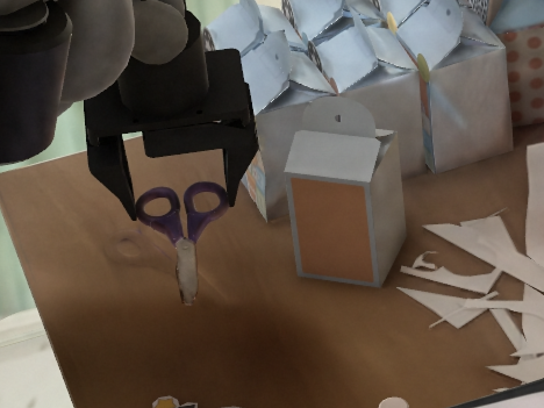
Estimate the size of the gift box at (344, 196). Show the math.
Real size ≈ 13.6 cm
Endpoints: (335, 96), (352, 283)
Apparent size = √((352 − 335)² + (283 − 96)²) = 188 px
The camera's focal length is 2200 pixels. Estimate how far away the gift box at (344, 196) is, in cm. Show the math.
Depth = focal length × real size / apparent size = 2200 × 13.6 / 188 = 159.1 cm
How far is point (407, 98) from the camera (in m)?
1.606
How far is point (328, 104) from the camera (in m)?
1.511
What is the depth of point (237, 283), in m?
1.567
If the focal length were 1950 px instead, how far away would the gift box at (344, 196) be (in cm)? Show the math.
Depth = focal length × real size / apparent size = 1950 × 13.6 / 188 = 141.1 cm
